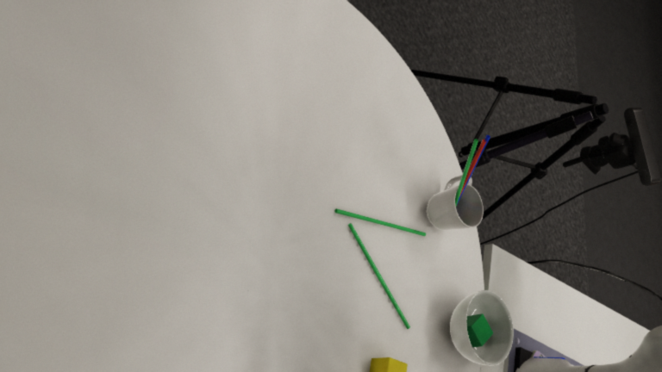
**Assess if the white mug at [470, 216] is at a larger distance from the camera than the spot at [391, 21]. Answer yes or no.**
no

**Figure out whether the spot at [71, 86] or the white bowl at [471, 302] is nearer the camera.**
spot at [71, 86]

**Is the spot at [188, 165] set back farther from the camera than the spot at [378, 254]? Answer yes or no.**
no

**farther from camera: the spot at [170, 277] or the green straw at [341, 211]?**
green straw at [341, 211]

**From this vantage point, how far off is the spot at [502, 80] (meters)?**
1.99

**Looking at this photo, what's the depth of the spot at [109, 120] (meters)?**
1.17

